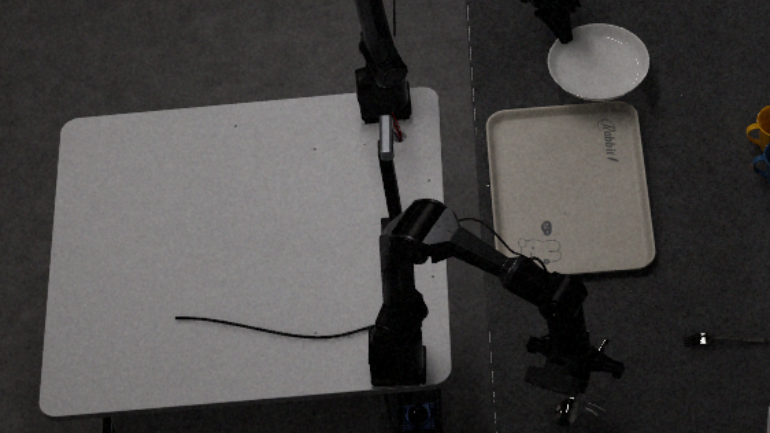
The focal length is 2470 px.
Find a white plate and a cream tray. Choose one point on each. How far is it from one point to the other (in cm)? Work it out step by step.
White plate: at (600, 54), depth ≈ 449.2 cm
Cream tray: at (587, 200), depth ≈ 434.7 cm
Gap in the image plane ≈ 26.9 cm
Depth gap = 449.2 - 434.7 = 14.5 cm
Total distance = √(gap in the image plane² + depth gap²) = √(26.9² + 14.5²) = 30.6 cm
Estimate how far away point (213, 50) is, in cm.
579.0
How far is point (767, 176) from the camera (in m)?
4.329
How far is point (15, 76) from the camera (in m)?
5.780
